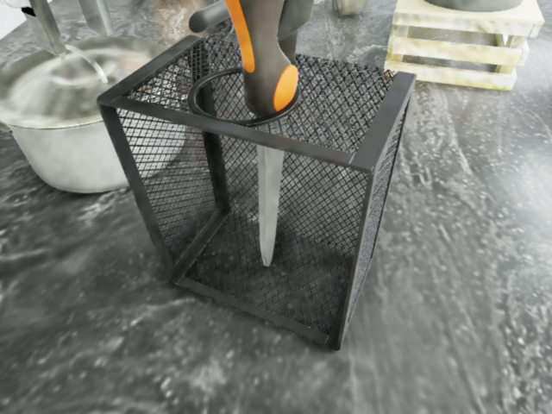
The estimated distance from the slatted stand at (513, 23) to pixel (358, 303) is 25.9 centimetres.
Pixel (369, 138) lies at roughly 11.3 centimetres from the camera.
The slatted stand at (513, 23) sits 30.3 centimetres from the camera.
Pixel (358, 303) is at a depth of 19.9 centimetres.
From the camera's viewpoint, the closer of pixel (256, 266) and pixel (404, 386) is pixel (404, 386).
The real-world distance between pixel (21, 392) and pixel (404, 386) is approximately 16.7 centimetres.
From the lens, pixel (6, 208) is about 25.4 centimetres away.
